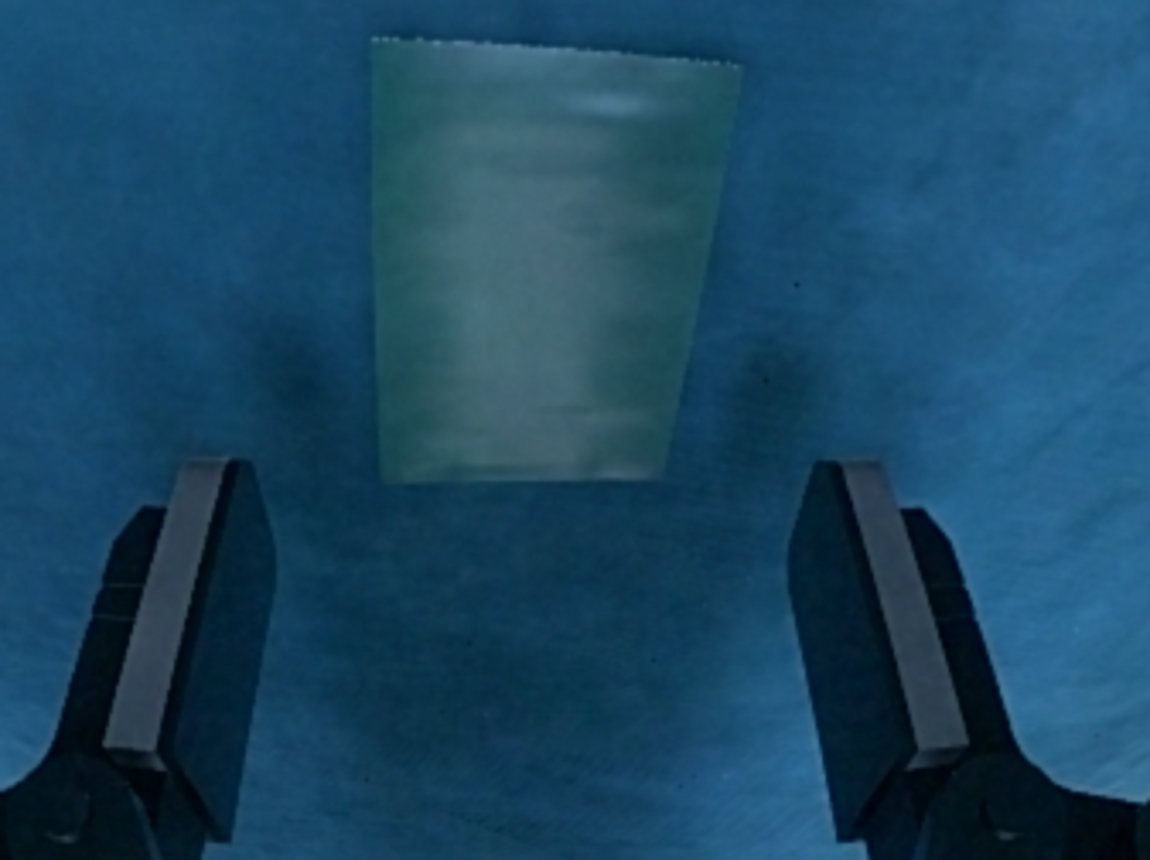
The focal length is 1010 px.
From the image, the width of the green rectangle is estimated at 5 cm.
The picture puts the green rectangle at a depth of 15 cm.
